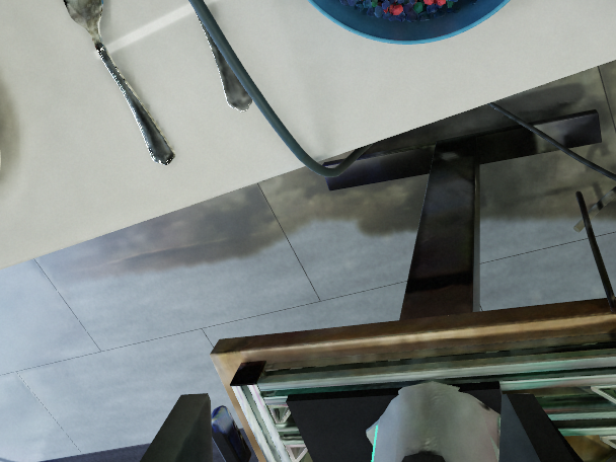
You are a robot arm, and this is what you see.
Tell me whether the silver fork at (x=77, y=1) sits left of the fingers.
yes
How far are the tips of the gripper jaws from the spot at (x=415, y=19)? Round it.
~0.28 m
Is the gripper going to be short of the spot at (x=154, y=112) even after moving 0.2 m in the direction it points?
yes
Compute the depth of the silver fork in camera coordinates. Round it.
~0.45 m
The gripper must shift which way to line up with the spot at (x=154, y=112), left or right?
left
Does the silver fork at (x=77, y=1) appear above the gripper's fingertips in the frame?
yes
